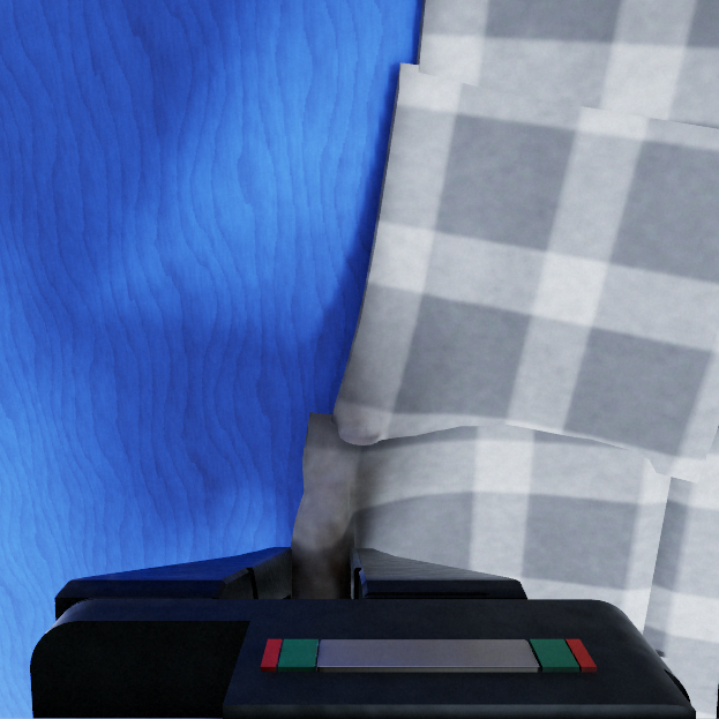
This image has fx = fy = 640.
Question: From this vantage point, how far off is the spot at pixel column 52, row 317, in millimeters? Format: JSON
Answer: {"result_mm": 210}

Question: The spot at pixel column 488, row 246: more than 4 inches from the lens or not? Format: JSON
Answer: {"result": true}

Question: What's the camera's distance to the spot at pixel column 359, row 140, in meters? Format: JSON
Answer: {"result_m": 0.155}

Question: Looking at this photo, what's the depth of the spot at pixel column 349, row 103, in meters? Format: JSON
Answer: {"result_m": 0.153}

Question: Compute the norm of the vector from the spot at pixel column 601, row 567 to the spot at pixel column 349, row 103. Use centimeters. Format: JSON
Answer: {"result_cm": 13.2}

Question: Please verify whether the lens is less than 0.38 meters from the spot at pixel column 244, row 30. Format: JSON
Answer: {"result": true}

